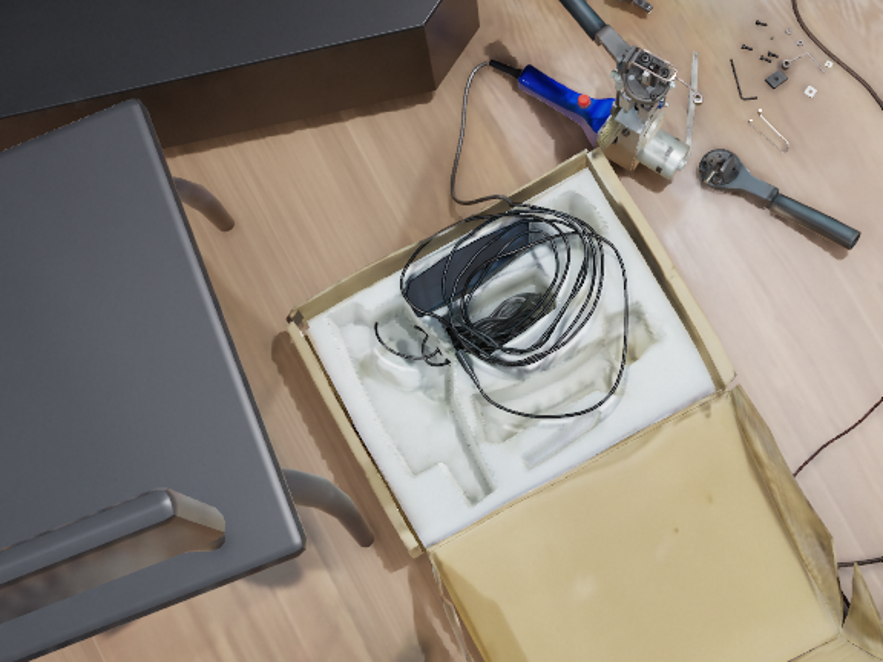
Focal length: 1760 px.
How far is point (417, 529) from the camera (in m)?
1.824
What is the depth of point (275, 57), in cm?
176.0
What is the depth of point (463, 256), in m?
1.868
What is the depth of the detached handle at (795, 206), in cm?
185.9
